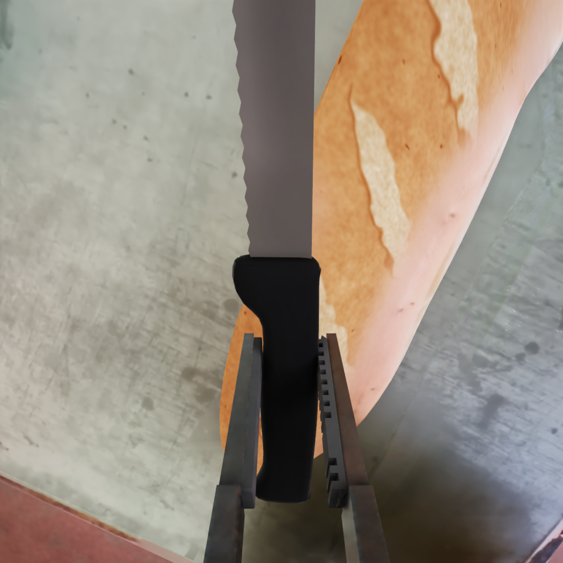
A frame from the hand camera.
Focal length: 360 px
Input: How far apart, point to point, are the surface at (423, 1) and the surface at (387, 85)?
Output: 3.5 cm.
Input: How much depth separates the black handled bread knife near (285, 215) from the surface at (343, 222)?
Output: 6.7 cm.
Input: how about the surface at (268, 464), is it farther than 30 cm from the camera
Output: Nope.
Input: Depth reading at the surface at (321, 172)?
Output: 17.6 cm.
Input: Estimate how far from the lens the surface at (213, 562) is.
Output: 7.8 cm.
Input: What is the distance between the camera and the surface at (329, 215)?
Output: 17.7 cm.
